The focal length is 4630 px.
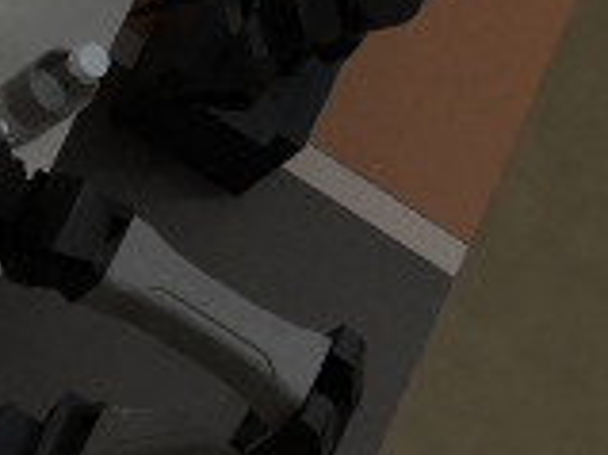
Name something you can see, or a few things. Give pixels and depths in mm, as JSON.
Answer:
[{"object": "clear bottle", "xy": [51, 86], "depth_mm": 3803}]

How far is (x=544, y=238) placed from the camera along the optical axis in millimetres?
5049

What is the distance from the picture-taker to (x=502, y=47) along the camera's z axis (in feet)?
14.29

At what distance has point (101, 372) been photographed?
4.05 metres

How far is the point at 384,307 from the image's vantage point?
13.802 ft

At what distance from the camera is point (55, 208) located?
340.6cm

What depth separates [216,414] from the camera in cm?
357.2

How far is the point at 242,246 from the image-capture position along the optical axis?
4160 millimetres

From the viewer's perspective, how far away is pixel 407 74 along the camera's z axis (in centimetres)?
429.8
